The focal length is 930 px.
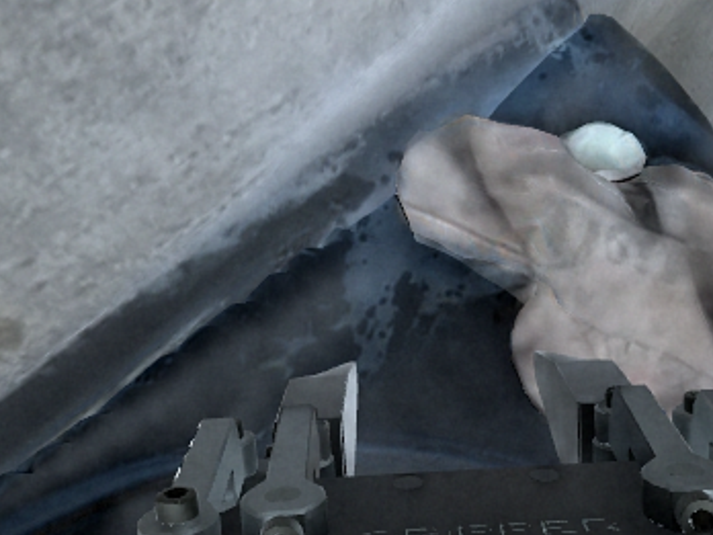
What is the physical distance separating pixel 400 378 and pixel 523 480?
20.7cm

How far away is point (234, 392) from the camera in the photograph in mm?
344

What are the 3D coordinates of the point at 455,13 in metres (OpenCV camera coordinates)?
(0.036, -0.091, 0.329)

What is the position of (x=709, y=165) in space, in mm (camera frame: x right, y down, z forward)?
(135, -39, 348)

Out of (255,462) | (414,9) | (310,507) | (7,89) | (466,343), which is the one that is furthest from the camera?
(466,343)

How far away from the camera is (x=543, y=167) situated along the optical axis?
1.073 feet

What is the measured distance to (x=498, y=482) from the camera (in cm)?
13.6

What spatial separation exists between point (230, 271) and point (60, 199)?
119 millimetres

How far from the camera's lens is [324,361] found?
0.345 meters

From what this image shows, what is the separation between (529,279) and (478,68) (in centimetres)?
10.0

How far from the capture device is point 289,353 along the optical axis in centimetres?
34.6

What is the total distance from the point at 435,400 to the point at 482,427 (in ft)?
0.063

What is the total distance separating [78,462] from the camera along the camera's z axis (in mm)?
335

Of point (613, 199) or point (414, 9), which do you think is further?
point (613, 199)

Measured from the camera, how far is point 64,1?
195mm

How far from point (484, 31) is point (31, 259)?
0.190 meters

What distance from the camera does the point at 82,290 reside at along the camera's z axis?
0.290m

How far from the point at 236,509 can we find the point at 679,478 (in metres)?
0.060

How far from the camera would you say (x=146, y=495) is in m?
0.356

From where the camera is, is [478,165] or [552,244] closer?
[552,244]

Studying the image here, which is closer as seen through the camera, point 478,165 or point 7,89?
point 7,89

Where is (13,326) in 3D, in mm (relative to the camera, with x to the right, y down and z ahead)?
(-100, 17, 278)

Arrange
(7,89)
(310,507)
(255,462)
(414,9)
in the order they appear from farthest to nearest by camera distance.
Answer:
(414,9)
(7,89)
(255,462)
(310,507)
